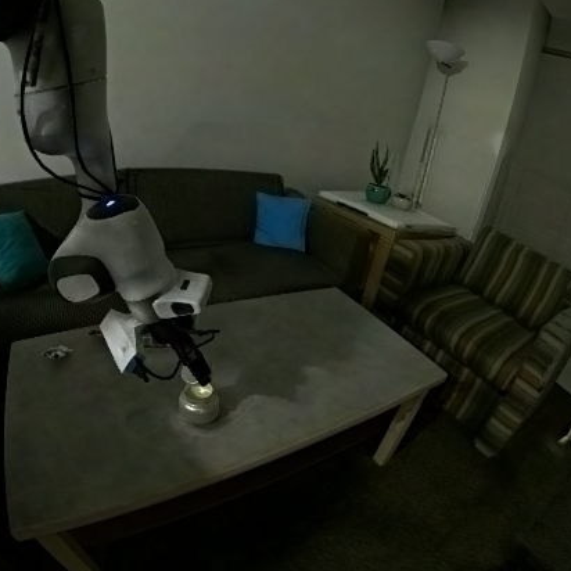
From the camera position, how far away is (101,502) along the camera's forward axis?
0.439 meters

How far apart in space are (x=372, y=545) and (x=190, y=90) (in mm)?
1974

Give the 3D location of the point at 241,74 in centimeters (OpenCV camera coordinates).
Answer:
(-23.5, -108.2, 155.9)

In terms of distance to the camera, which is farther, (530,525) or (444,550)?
(530,525)

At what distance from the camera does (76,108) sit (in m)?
0.290

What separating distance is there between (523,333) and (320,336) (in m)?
0.989

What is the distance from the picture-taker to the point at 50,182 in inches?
45.47

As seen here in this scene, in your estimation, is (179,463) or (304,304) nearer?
(179,463)

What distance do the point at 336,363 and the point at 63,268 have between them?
0.689m

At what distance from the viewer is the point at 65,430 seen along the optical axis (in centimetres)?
55.0

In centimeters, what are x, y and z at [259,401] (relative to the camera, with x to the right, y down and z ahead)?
(-5.8, 24.8, 72.3)

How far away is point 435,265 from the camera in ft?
4.954

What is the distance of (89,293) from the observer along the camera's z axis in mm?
420

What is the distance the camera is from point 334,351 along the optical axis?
938 mm

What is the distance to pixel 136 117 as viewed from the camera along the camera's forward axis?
4.624 feet

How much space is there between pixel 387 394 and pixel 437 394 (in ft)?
2.276

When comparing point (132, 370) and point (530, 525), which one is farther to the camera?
point (530, 525)
